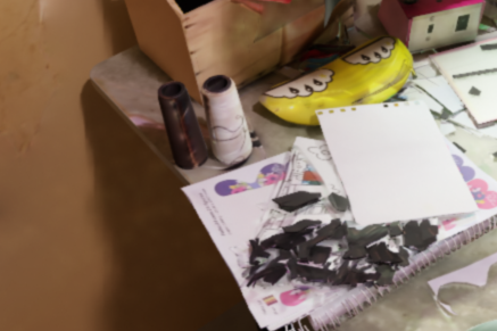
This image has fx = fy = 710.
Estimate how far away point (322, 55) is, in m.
1.032
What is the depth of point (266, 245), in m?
0.752
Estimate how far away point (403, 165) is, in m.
0.820
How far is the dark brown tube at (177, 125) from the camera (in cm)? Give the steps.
Real size ≈ 3.9 cm
Edges: (166, 129), (197, 121)
Apparent size = sqrt((197 - 166)^2 + (129 - 121)^2) = 32 px
Distance from the camera = focal length * real size / apparent size = 710 * 3.9 / 32 = 86.5 cm
